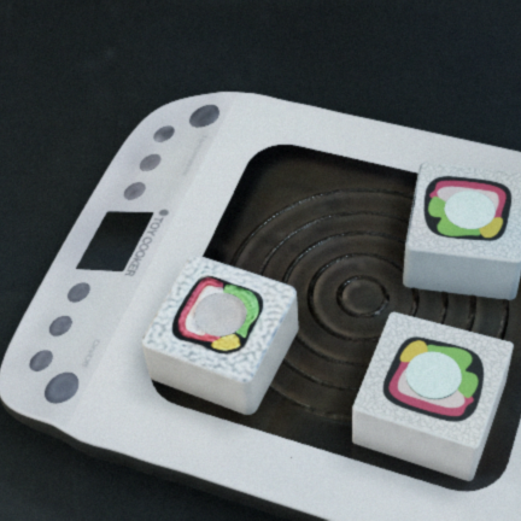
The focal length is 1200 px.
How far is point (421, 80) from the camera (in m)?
0.492
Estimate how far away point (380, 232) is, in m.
0.404
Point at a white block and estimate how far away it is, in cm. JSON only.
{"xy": [443, 244], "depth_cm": 37.3}
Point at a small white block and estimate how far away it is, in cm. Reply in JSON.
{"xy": [218, 304], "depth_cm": 36.8}
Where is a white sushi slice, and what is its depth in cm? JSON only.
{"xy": [435, 380], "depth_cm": 34.3}
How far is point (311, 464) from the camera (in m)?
0.356
